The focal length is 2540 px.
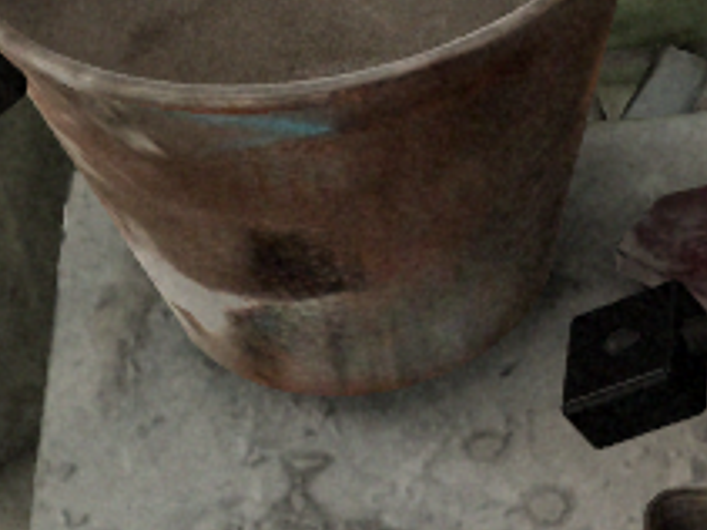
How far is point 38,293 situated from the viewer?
2051 mm

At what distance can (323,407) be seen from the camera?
1.000 m

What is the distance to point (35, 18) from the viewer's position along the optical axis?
38.59 inches

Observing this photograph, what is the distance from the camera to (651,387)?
760mm

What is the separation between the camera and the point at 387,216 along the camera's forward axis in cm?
89.9

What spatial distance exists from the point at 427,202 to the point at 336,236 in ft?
0.113

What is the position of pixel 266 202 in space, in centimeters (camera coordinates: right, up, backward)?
(-3.0, 2.2, -88.7)

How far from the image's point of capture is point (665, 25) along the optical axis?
2.020 metres

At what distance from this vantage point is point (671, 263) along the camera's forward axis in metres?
1.009

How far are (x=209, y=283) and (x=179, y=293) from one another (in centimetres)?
3.1

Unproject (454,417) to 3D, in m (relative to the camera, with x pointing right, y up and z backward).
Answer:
(0.039, -0.059, -0.987)

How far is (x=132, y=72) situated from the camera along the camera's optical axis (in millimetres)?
1042

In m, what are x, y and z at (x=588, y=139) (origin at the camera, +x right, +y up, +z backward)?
(0.101, 0.054, -1.094)

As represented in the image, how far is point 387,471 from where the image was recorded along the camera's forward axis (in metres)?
0.971
